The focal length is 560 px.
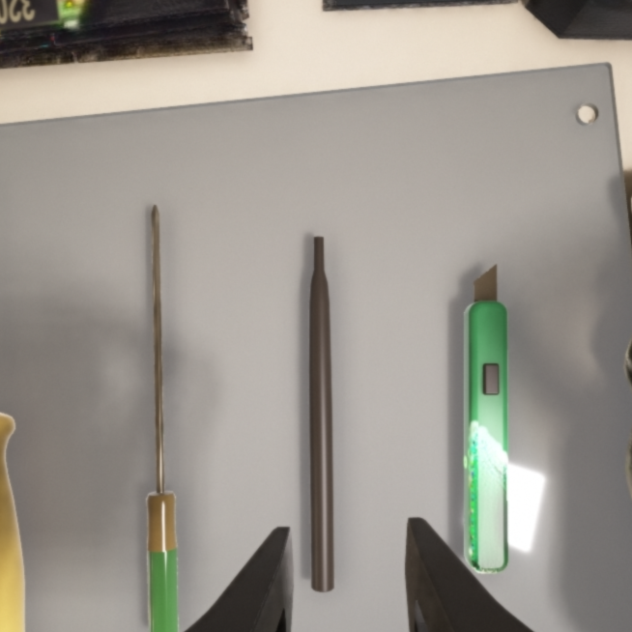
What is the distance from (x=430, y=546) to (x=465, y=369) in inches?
5.46

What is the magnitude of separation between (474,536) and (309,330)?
3.96 inches

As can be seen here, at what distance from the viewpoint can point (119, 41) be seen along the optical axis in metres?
0.24

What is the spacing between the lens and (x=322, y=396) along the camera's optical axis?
214mm

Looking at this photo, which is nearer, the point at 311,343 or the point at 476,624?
the point at 476,624

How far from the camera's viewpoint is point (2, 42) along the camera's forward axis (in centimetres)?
23.2

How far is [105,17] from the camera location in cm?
23.0

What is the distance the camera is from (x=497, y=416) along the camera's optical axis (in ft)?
0.69

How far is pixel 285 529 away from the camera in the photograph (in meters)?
0.10

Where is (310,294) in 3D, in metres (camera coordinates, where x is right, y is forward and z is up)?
(-0.002, 0.221, 0.008)

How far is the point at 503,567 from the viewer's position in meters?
0.20

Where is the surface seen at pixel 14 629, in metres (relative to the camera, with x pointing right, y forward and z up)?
(-0.111, 0.198, -0.116)

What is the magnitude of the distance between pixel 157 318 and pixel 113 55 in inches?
4.26

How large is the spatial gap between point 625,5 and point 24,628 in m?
0.33

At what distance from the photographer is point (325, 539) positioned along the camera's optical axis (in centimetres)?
20.9
